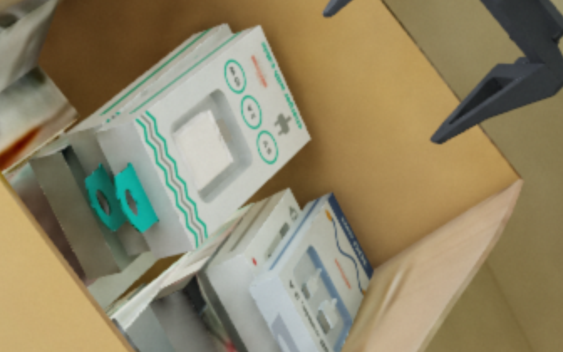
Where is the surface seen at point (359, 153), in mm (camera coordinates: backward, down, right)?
(-1045, -16, 57)

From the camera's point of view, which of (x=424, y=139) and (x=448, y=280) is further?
(x=424, y=139)

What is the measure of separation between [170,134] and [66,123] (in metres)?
0.189

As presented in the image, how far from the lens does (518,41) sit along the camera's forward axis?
0.858 m

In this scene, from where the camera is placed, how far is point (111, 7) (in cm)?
108.4

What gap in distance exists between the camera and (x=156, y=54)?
1.085 m

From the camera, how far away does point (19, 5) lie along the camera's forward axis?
98.7 centimetres

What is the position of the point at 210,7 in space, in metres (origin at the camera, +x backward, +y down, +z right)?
(-1.046, -0.123, -0.052)

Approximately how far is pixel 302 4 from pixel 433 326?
280 mm

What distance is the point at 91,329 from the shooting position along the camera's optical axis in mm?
669

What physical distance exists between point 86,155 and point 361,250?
253mm

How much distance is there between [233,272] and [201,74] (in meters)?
0.131

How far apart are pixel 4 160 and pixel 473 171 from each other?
12.96 inches

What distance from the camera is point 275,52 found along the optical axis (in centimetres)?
103.9

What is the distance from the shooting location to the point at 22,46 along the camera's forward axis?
3.311 feet

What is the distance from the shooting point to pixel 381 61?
1.005 metres

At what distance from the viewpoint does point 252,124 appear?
0.972 meters

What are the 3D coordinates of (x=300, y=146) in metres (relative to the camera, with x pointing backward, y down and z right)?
(-1.016, -0.021, 0.014)

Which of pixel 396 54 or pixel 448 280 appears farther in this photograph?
pixel 396 54

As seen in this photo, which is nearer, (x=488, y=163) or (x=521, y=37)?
(x=521, y=37)

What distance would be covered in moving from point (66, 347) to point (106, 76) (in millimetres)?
463

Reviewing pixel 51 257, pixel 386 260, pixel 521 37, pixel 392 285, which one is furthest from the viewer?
pixel 386 260

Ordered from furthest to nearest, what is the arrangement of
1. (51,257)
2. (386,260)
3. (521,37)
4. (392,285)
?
(386,260), (392,285), (521,37), (51,257)
